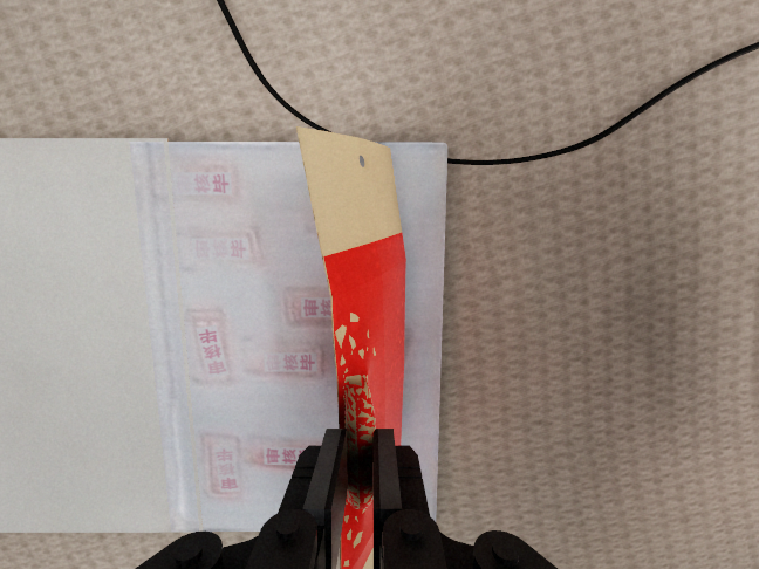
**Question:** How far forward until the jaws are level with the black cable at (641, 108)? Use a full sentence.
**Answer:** The along-axis distance from the fingertips to the black cable at (641, 108) works out to 68 mm.

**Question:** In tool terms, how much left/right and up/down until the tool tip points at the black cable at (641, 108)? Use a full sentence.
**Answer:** Lining up the fingers on the black cable at (641, 108) means moving them 132 mm right and 133 mm up.

